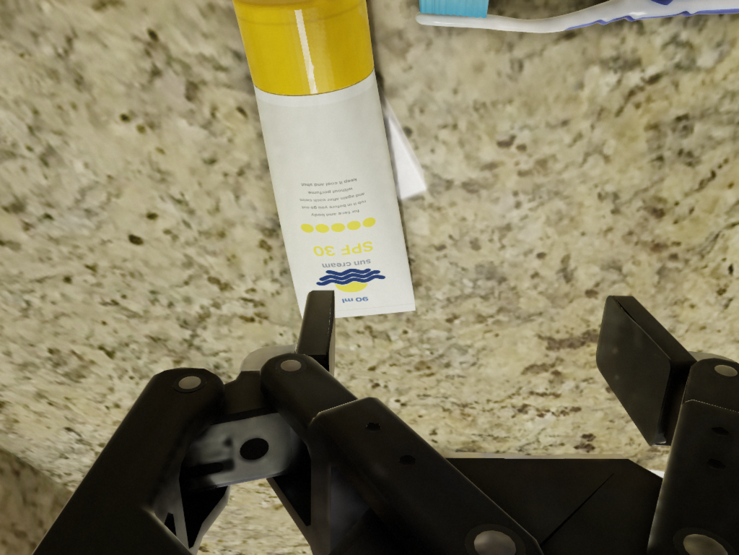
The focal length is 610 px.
How far off is the white tube near (301, 127) from point (709, 235) (centimetres)?
19 centimetres.

how far point (133, 201) from point (278, 24)
Measure in centimetres.
12 centimetres.

Depth comparison between point (299, 377) and the white tube near (301, 127): which is farther?
The white tube near (301, 127).

please estimate depth for point (133, 201)
Measure in centimetres.
27 centimetres.

From the camera, how far is point (204, 540) (centimetres)?
48 centimetres.

Find the distance between point (39, 326) and the camera. Measure in centimetres.
32 centimetres.

What is the depth value of point (278, 24) (centimetres)?
19 centimetres.

closest to cam between point (369, 441) and point (709, 235)?
Point (369, 441).

